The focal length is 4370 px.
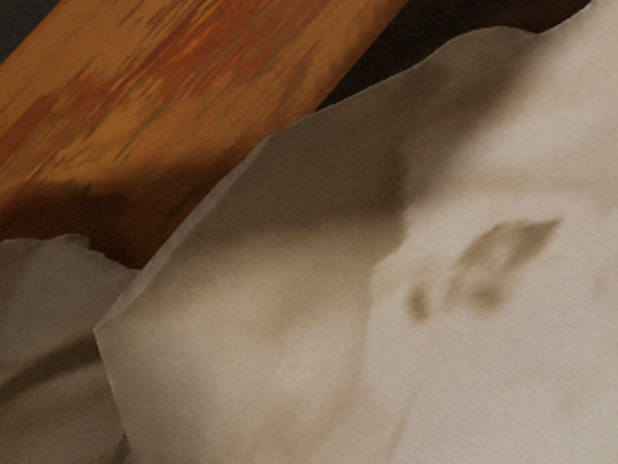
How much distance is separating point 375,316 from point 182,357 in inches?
1.57

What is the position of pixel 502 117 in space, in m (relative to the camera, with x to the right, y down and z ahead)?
(0.025, -0.015, 0.567)

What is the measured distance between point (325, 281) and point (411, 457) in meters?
0.047

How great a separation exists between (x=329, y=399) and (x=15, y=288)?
148mm

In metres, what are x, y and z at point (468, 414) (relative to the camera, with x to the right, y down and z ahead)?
(0.019, 0.022, 0.516)

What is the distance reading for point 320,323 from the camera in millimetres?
557

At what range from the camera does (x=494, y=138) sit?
56.3 cm

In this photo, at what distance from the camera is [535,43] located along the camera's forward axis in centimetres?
58.0

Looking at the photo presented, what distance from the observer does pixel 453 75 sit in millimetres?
588

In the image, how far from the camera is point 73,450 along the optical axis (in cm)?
62.3

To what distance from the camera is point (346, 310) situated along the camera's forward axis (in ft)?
1.817

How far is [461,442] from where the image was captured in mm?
513

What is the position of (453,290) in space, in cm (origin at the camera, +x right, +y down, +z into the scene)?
(1.8, 0.7, 53.6)

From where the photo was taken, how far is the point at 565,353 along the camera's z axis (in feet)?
1.674

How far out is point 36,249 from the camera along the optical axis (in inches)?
27.38
